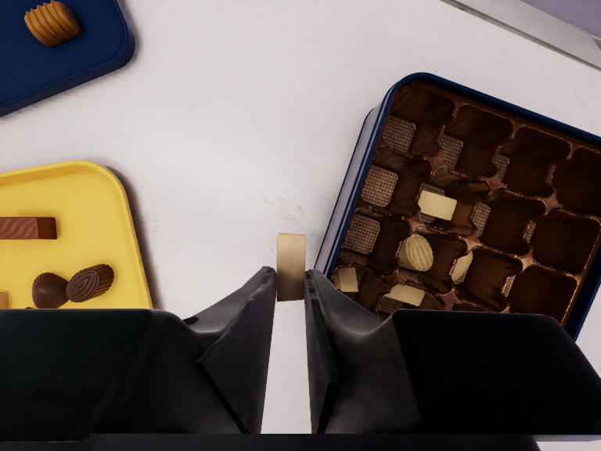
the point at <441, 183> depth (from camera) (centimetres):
22.8
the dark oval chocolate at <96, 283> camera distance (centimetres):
22.0
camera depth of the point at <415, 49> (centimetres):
23.1
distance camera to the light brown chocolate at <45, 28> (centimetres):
20.5
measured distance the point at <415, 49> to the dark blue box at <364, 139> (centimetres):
9.8
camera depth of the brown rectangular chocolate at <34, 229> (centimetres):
21.6
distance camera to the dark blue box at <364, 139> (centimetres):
20.9
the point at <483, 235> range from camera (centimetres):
24.1
